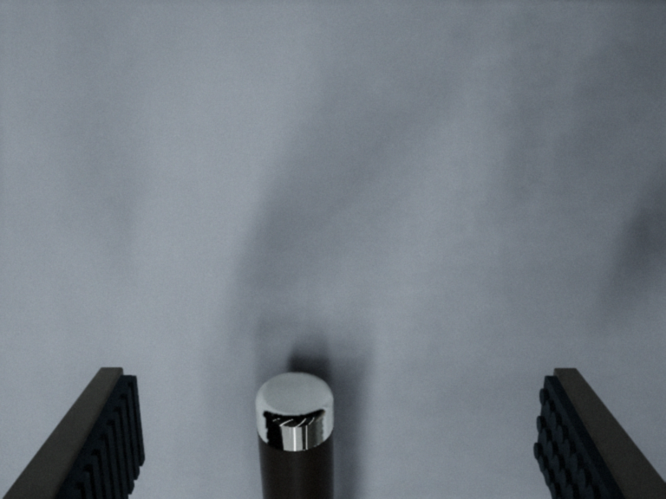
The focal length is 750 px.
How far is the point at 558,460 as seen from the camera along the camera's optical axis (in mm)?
130

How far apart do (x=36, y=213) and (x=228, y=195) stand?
45 mm

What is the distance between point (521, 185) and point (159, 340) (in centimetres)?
9.6

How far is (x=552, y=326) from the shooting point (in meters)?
0.185

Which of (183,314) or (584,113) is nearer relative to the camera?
(584,113)

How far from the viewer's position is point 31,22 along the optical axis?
153 millimetres

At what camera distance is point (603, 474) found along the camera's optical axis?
0.371 feet

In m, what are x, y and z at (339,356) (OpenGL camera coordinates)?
(0.002, -0.027, -0.189)

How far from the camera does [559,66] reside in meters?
0.156

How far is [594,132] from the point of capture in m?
0.162

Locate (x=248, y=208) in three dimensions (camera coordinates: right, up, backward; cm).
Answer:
(-1.9, 0.9, -17.1)

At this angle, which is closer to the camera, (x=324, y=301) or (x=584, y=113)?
(x=584, y=113)

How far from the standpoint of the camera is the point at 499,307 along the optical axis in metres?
0.183

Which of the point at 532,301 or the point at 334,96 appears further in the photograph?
the point at 532,301

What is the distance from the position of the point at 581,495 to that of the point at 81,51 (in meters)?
0.128

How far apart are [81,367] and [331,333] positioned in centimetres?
6.5

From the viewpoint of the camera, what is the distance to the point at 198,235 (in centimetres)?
17.4

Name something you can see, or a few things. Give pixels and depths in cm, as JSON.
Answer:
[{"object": "dark brown comb", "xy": [279, 415], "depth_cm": 17.0}]
